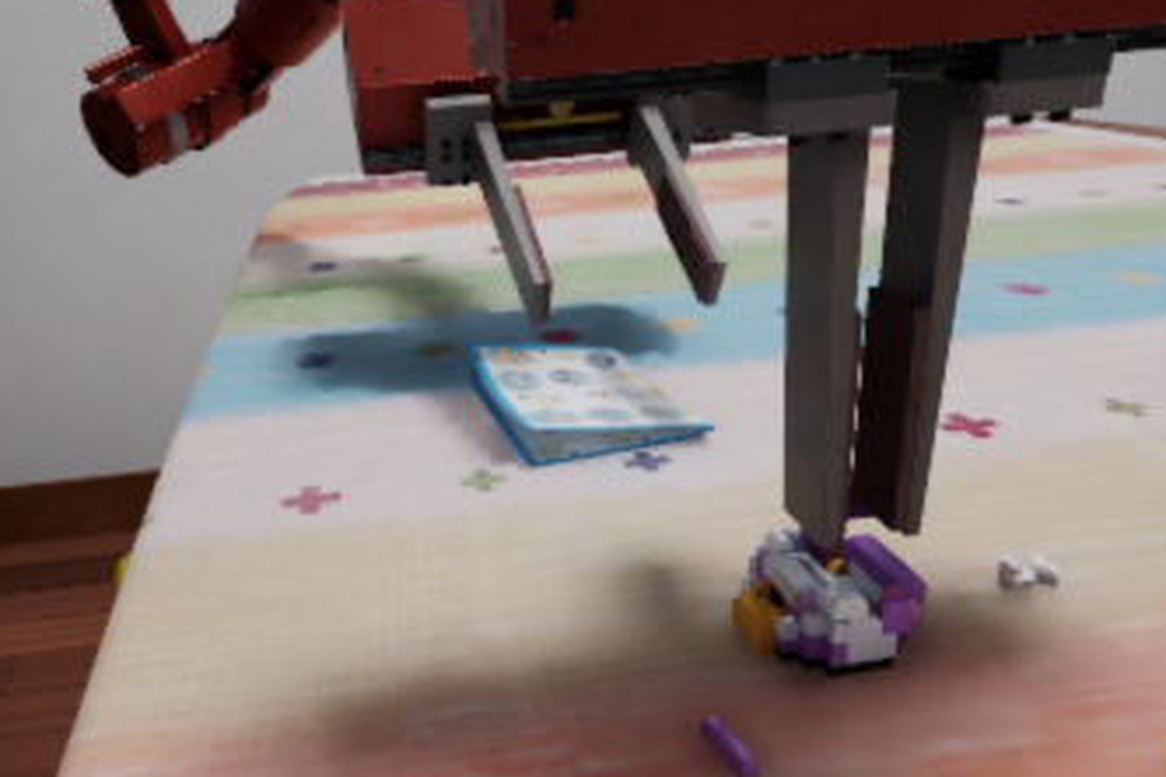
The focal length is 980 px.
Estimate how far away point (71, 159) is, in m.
1.68
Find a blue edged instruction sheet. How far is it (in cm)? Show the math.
Position in the image: (554, 414)
Endpoints: (483, 406), (678, 406)
Size in pixels = 678 − 483 = 195 px
Real size ≈ 7.9 cm
Distance from the camera = focal length × real size ÷ size in pixels = 980 × 7.9 ÷ 195 = 39.7 cm
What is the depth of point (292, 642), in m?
0.26
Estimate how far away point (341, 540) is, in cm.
30.9
